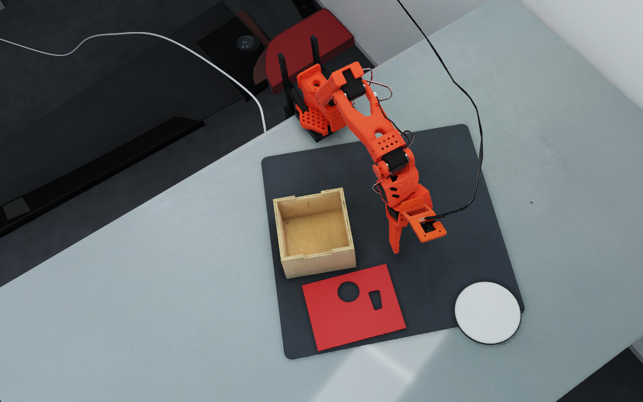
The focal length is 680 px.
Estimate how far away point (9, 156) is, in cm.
226.4
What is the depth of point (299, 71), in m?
2.29
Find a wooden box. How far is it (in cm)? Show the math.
Location: (311, 227)
Endpoints: (307, 195), (320, 273)
Size in pixels = √((320 - 307)² + (273 - 195)²) = 79 px
Physical size ≈ 13.6 cm
Distance = focal length × physical size / size in pixels = 680 × 13.6 / 79 = 117.1 cm
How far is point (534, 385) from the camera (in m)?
1.06
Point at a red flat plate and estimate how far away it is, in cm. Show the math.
Location: (331, 315)
Endpoints: (310, 318), (396, 296)
Size in pixels = √((396 - 310)² + (318 - 296)²) = 89 px
Physical size ≈ 15.0 cm
Distance = focal length × physical size / size in pixels = 680 × 15.0 / 89 = 114.6 cm
